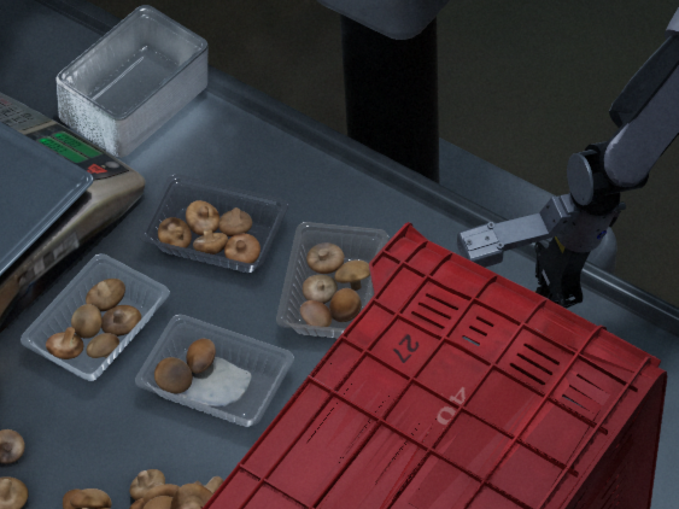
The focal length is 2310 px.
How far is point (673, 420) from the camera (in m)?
2.778
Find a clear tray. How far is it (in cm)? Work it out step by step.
Position in the image: (264, 382)
Edges: (153, 348), (275, 392)
Size in the image = sqrt((275 - 153)**2 + (392 - 348)**2) = 130 px
Physical size ~ 16.7 cm
Distance from the camera = focal length * physical size / size in the image = 2310 * 16.7 / 130 = 296.7 cm
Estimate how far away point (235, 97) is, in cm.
312.8
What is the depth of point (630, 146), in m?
2.532
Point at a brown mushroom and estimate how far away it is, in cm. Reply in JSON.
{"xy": [215, 246], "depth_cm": 294.4}
